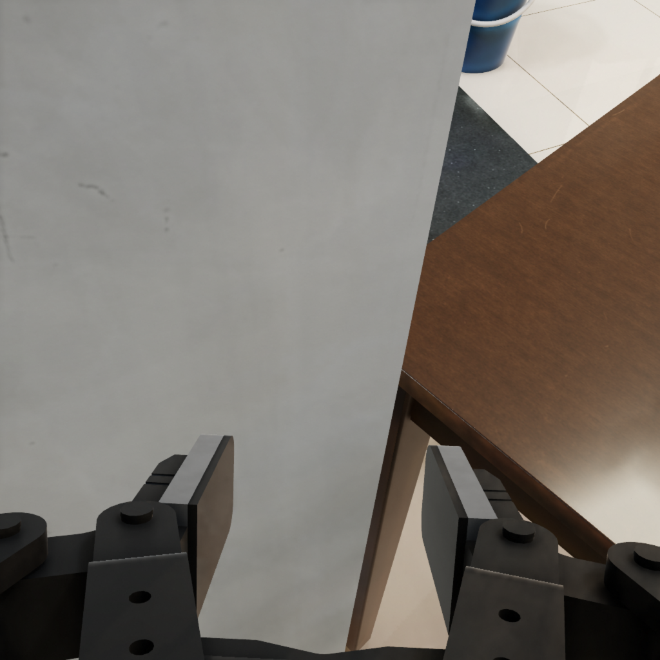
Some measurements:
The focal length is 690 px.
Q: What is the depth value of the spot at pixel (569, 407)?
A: 40.5 centimetres.
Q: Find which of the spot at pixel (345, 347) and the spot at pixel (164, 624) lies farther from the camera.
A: The spot at pixel (345, 347).
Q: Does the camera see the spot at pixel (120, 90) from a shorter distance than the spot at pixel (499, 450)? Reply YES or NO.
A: YES.
